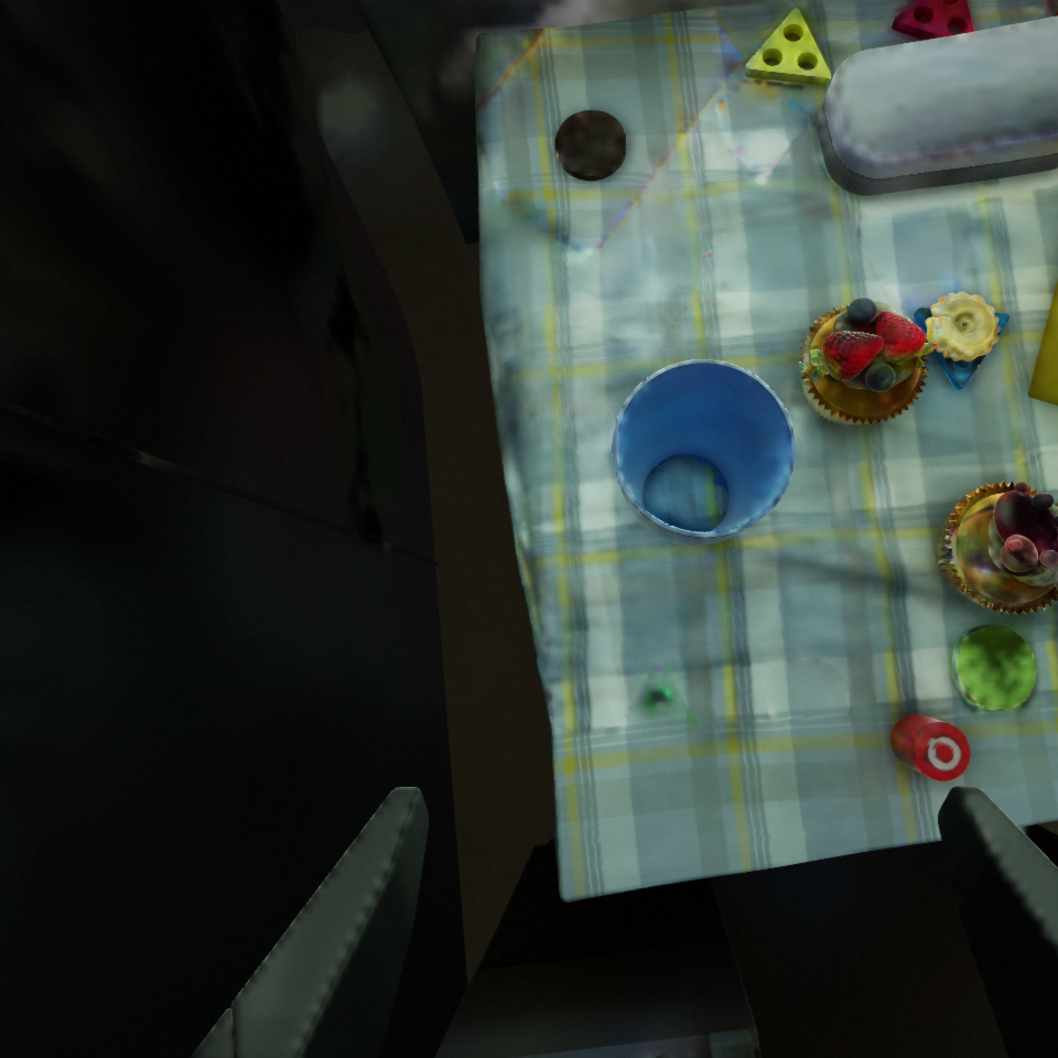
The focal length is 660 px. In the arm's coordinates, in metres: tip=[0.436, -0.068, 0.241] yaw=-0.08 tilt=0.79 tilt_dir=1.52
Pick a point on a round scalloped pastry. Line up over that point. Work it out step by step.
Round scalloped pastry: pixel (961, 327)
Spot straight below the gripper: (651, 679)
Offset right in the picture ≈ 0.177 m
Offset up in the picture ≈ 0.198 m
Picture right, in the arm's axes = (cos(yaw), sin(yaw)) = (cos(-0.08), sin(-0.08)) = (0.997, -0.080)
Picture up, in the arm's axes = (-sin(yaw), cos(yaw)) = (0.080, 0.997)
Move = offset right × picture right + offset up × picture up = 0.177 × (0.997, -0.080) + 0.198 × (0.080, 0.997) = (0.192, 0.183) m
Goal = tip + move = (0.436, -0.068) + (0.192, 0.183) = (0.628, 0.115) m
Distance to move = √(0.192² + 0.183²) = 0.265 m
Lined up to begin with (within 0.02 m)? 0.265 ≥ 0.02, so no
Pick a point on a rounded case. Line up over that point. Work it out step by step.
Rounded case: pixel (899, 122)
Spot straight below the gripper: (651, 679)
Offset right in the picture ≈ 0.139 m
Offset up in the picture ≈ 0.308 m
Picture right, in the arm's axes = (cos(yaw), sin(yaw)) = (cos(-0.08), sin(-0.08)) = (0.997, -0.080)
Picture up, in the arm's axes = (-sin(yaw), cos(yaw)) = (0.080, 0.997)
Move = offset right × picture right + offset up × picture up = 0.139 × (0.997, -0.080) + 0.308 × (0.080, 0.997) = (0.163, 0.296) m
Goal = tip + move = (0.436, -0.068) + (0.163, 0.296) = (0.599, 0.228) m
Distance to move = √(0.163² + 0.296²) = 0.338 m
Lined up to begin with (within 0.02 m)? 0.338 ≥ 0.02, so no
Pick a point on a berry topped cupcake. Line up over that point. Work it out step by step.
Berry topped cupcake: pixel (1003, 549)
Spot straight below the gripper: (651, 679)
Offset right in the picture ≈ 0.164 m
Offset up in the picture ≈ 0.065 m
Picture right, in the arm's axes = (cos(yaw), sin(yaw)) = (cos(-0.08), sin(-0.08)) = (0.997, -0.080)
Picture up, in the arm's axes = (-sin(yaw), cos(yaw)) = (0.080, 0.997)
Move = offset right × picture right + offset up × picture up = 0.164 × (0.997, -0.080) + 0.065 × (0.080, 0.997) = (0.169, 0.052) m
Goal = tip + move = (0.436, -0.068) + (0.169, 0.052) = (0.605, -0.016) m
Distance to move = √(0.169² + 0.052²) = 0.177 m
Lined up to begin with (within 0.02 m)? 0.177 ≥ 0.02, so no
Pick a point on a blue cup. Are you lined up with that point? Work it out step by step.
Blue cup: pixel (691, 392)
Spot straight below the gripper: (651, 679)
Offset right in the picture ≈ 0.017 m
Offset up in the picture ≈ 0.138 m
Picture right, in the arm's axes = (cos(yaw), sin(yaw)) = (cos(-0.08), sin(-0.08)) = (0.997, -0.080)
Picture up, in the arm's axes = (-sin(yaw), cos(yaw)) = (0.080, 0.997)
Move = offset right × picture right + offset up × picture up = 0.017 × (0.997, -0.080) + 0.138 × (0.080, 0.997) = (0.028, 0.136) m
Goal = tip + move = (0.436, -0.068) + (0.028, 0.136) = (0.464, 0.068) m
Distance to move = √(0.028² + 0.136²) = 0.139 m
Lined up (within 0.02 m)? 0.139 ≥ 0.02, so no
